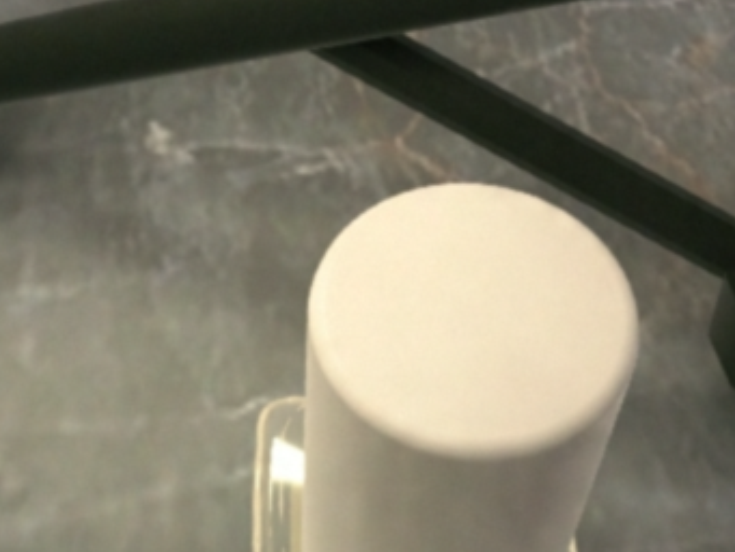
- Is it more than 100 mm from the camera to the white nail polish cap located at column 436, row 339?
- no
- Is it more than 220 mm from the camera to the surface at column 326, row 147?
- no
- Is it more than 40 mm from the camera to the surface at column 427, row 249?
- yes
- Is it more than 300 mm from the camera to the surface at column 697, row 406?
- no
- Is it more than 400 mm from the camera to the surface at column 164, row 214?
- no
